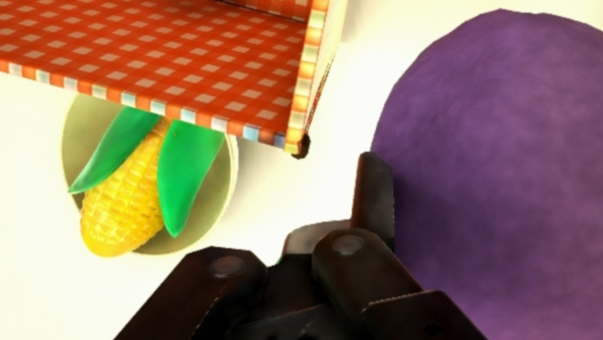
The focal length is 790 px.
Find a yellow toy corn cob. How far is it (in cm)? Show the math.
Position in the image: (161, 170)
Endpoints: (89, 161), (191, 208)
Apparent size = √((191 - 89)² + (208 - 161)²) = 112 px
Real size ≈ 4.5 cm
Distance from the camera = focal length · real size / apparent size = 790 · 4.5 / 112 = 31.7 cm
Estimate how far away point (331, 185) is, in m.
0.34
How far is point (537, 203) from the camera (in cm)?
13.6
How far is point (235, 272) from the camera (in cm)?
11.5
